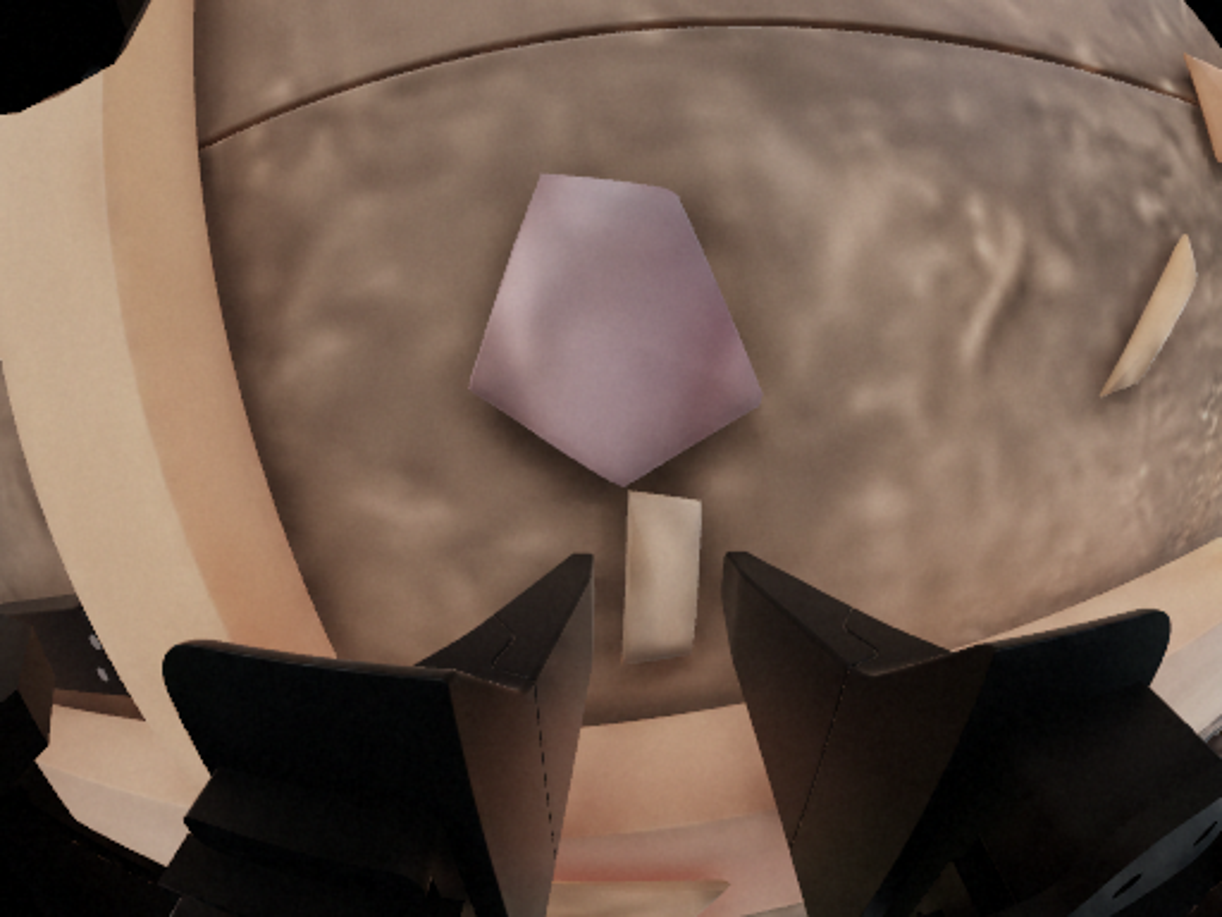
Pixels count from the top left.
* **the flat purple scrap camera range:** 9.0 cm
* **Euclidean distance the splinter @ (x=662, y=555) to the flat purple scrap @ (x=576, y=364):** 3.9 cm
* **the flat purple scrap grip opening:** 4.6 cm
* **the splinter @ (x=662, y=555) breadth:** 1.4 cm
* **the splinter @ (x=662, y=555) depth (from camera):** 10.3 cm
